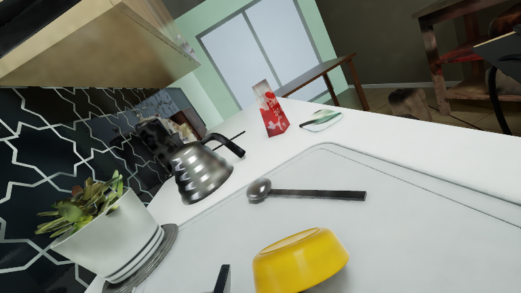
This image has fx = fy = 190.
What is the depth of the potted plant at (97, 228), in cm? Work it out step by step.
Physical span ≈ 14.7 cm
Opposite edges: (72, 196), (132, 274)
Span in pixels = sqrt((132 - 72)^2 + (274 - 196)^2) = 98 px
Distance from the camera = focal length * physical span / span in pixels = 190 * 14.7 / 98 = 28.5 cm
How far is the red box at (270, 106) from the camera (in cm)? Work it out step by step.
Physical span ≈ 15.5 cm
Opposite edges: (262, 80), (280, 134)
Span in pixels = sqrt((280 - 262)^2 + (134 - 80)^2) = 57 px
Distance from the camera = focal length * physical span / span in pixels = 190 * 15.5 / 57 = 51.7 cm
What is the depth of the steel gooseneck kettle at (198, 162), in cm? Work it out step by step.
Physical span ≈ 18.5 cm
Opposite edges: (172, 171), (244, 149)
Span in pixels = sqrt((244 - 172)^2 + (171 - 149)^2) = 75 px
Distance from the camera = focal length * physical span / span in pixels = 190 * 18.5 / 75 = 46.9 cm
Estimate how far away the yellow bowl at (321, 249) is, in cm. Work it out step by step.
Physical span ≈ 6.9 cm
Opposite edges: (253, 281), (341, 243)
Span in pixels = sqrt((341 - 253)^2 + (281 - 243)^2) = 96 px
Distance from the camera = focal length * physical span / span in pixels = 190 * 6.9 / 96 = 13.7 cm
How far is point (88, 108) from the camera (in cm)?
63.0
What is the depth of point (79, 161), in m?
0.501
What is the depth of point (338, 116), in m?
0.438
